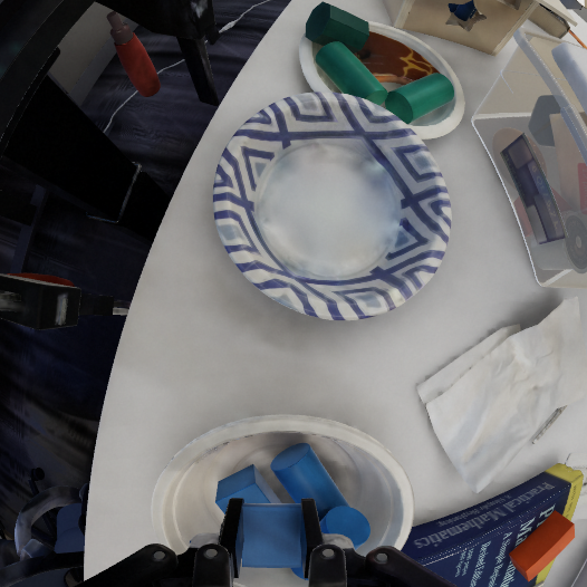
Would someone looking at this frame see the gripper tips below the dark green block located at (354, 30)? Yes.
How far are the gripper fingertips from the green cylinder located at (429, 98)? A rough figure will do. 29 cm.
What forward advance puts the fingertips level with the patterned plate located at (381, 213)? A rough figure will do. 7 cm.
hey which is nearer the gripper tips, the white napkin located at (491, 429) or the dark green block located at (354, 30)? The white napkin.
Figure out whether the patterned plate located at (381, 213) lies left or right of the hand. Right.
